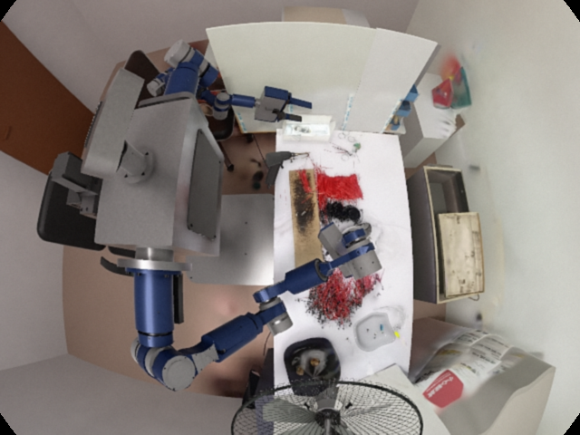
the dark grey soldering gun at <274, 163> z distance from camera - 99.1 centimetres
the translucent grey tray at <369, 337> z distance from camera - 85.8 centimetres
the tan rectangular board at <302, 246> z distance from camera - 93.5 centimetres
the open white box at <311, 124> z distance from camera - 100.7 centimetres
